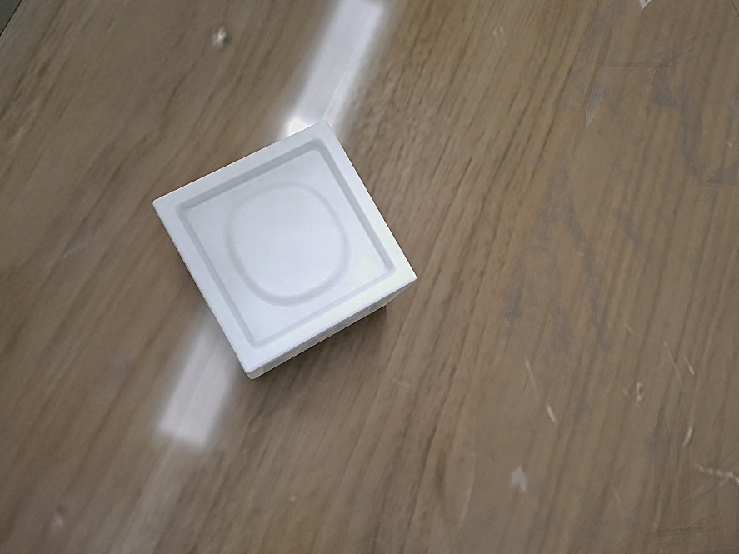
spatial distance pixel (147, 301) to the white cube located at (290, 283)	0.070 m
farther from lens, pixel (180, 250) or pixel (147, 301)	Pixel (147, 301)
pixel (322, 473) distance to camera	0.235 m
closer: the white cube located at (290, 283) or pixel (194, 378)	The white cube located at (290, 283)
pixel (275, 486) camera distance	0.233 m
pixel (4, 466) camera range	0.223 m
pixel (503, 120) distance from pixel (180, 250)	0.138 m
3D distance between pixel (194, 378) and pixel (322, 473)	0.053 m
